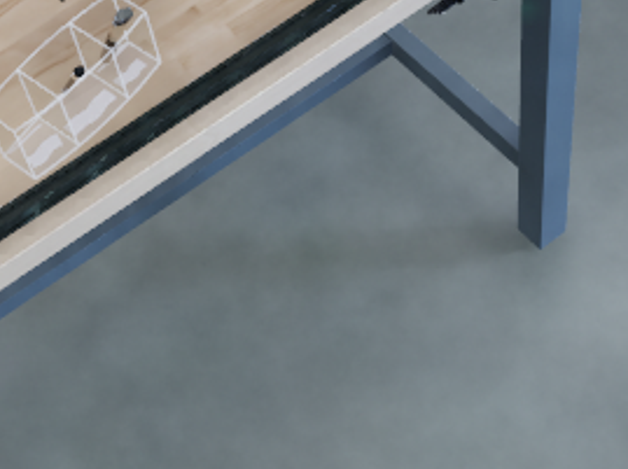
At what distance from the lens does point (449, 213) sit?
2.234m

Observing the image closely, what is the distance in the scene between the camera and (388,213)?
2.245 meters

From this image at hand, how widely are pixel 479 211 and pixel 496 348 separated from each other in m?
0.235

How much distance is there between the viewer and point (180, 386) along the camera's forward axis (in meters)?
2.119

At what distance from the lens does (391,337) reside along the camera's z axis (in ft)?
6.980

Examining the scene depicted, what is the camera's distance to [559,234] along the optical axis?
7.133 ft

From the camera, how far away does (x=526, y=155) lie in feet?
6.631

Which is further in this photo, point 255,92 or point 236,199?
point 236,199

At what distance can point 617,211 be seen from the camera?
220.5 cm

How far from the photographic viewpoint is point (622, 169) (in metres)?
2.244

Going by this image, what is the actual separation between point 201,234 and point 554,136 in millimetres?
584

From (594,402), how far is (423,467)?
0.250 metres

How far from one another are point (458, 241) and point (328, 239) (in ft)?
0.637

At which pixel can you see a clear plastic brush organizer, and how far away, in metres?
(22,108), 1.412 metres

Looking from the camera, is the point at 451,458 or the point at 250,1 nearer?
the point at 250,1

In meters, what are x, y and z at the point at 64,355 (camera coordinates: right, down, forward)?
(-0.370, 0.180, 2.167)

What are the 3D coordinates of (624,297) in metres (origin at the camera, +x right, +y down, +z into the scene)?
(0.438, 0.090, 2.124)

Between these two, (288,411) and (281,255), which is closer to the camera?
(288,411)
